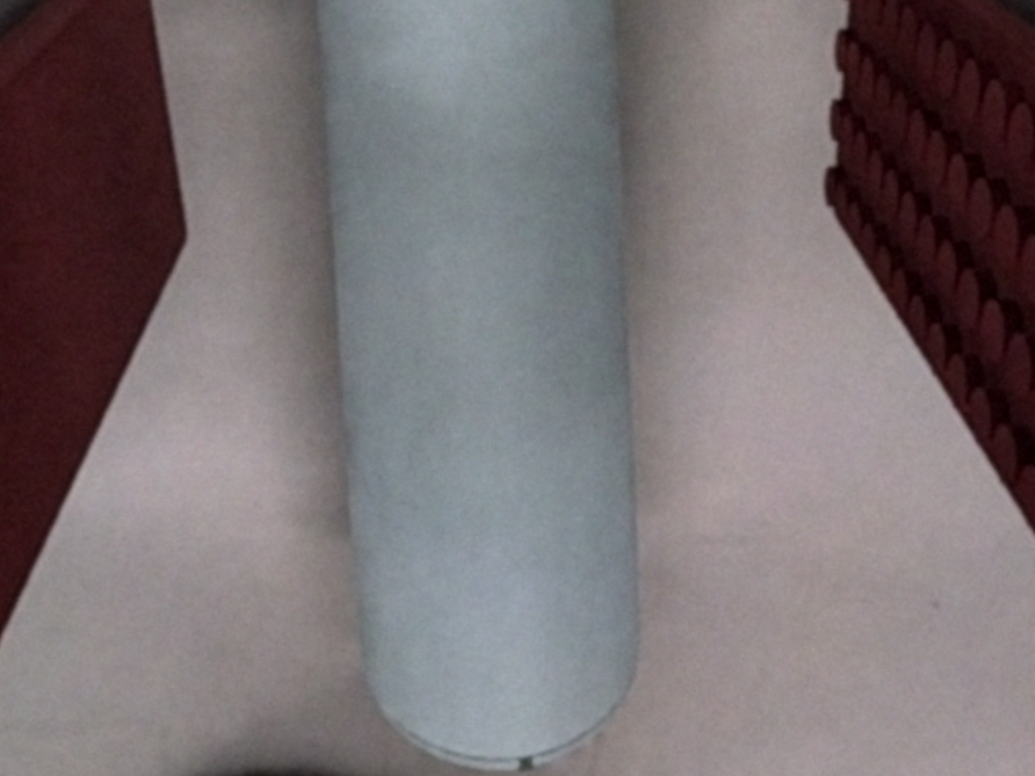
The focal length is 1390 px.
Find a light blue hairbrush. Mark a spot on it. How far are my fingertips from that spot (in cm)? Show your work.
Where the fingertips would meet: pixel (499, 87), depth ≈ 10.2 cm
Light blue hairbrush: pixel (516, 384), depth ≈ 11.0 cm
Ahead = object depth - fingertip depth = 11.0 - 10.2 = 0.8 cm
Right of the fingertips ≈ 0.1 cm
Down from the fingertips ≈ 2.2 cm
Straight-line distance = sqrt(ahead^2 + right^2 + down^2) = sqrt(0.8^2 + 0.1^2 + 2.2^2) = 2.3 cm
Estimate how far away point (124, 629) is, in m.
0.166
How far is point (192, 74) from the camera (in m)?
0.122
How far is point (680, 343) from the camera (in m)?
0.151
